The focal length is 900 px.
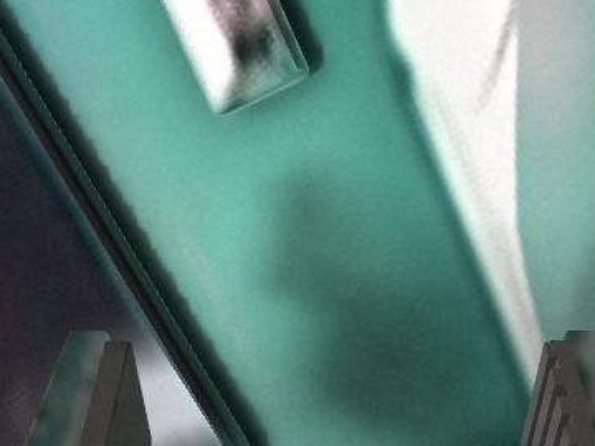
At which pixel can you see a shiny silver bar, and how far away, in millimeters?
(228, 37), 144 millimeters

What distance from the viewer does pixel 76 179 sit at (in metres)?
0.154

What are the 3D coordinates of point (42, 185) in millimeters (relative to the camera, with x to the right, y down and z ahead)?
(-43, -6, 153)

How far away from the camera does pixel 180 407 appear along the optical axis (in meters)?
0.153

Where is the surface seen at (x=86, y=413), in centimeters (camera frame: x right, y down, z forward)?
(-2.3, 2.1, 9.9)

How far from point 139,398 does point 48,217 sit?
0.171 ft

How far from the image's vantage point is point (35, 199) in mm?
154

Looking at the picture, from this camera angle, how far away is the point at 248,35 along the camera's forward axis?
0.470 ft

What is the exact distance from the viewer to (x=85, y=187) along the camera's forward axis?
6.08 inches

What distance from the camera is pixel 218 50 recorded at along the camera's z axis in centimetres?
14.4

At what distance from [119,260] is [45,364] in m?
0.023

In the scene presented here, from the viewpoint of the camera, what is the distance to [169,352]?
152 millimetres

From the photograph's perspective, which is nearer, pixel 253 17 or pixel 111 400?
pixel 111 400

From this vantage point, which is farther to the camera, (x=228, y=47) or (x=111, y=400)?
(x=228, y=47)

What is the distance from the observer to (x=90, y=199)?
0.154 meters

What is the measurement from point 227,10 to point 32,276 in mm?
56
